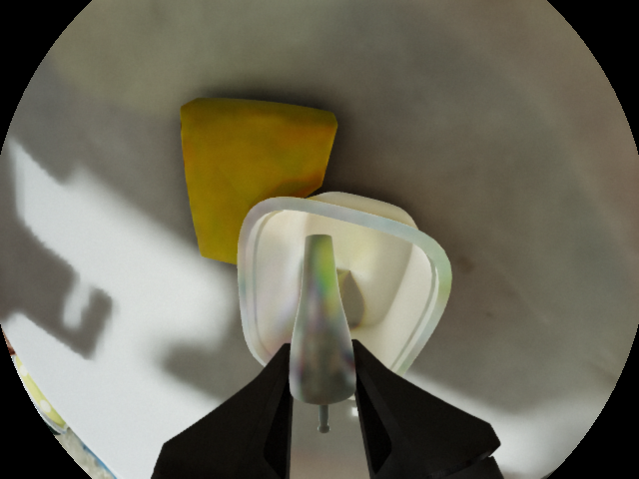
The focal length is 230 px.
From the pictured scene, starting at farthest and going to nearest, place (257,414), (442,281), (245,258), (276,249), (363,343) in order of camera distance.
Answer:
1. (363,343)
2. (276,249)
3. (245,258)
4. (442,281)
5. (257,414)

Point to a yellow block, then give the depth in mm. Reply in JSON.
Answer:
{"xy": [267, 156], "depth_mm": 98}

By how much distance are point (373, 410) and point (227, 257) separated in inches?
4.95

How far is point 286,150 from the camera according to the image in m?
0.097

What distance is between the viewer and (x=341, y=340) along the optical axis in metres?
0.082

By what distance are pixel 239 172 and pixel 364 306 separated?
0.396 feet

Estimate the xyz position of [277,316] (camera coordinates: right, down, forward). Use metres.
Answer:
(-0.028, 0.051, 0.143)

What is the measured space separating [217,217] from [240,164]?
38 mm

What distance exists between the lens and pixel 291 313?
0.158 m

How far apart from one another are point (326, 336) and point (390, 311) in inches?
3.08

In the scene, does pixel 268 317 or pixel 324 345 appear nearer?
pixel 324 345

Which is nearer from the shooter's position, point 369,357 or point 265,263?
point 369,357

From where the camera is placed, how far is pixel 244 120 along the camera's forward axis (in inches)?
3.32

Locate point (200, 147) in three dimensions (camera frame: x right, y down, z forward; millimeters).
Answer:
(-56, -43, 90)

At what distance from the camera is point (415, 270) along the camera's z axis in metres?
0.111

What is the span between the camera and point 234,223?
12.6 cm

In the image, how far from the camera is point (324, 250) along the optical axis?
0.092 meters

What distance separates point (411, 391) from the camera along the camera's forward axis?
5.0 cm
